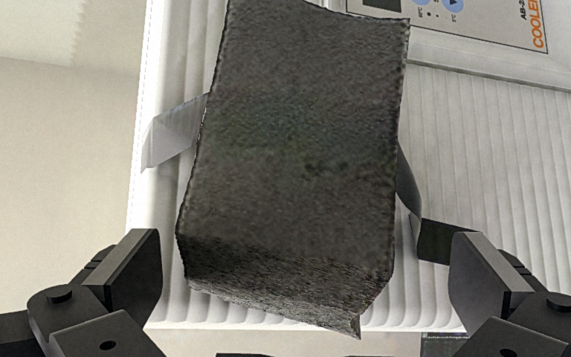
1. What's the range from the camera to the dark grey foam block seen at (279, 141) in inches? Digits only.
5.7
2. please estimate depth for point (120, 233)
[inches] Digits only.
41.7
3. Which lies at the greater depth: point (328, 242) or point (410, 301)?
point (410, 301)
4. How distant is point (540, 203) from the dark grey foam block seen at (279, 141) in inches? Digits only.
6.7
5. Any idea how far point (120, 233) is from point (328, 242) in inches? Digits only.
39.3
6. Figure out whether point (181, 34) or point (427, 338) is nearer the camera.
point (181, 34)
7. For this image, determine the depth of point (540, 203). [inches] Digits only.
9.8
8. What depth would a depth sensor at the camera report for point (135, 177) in inches? Digits only.
9.0
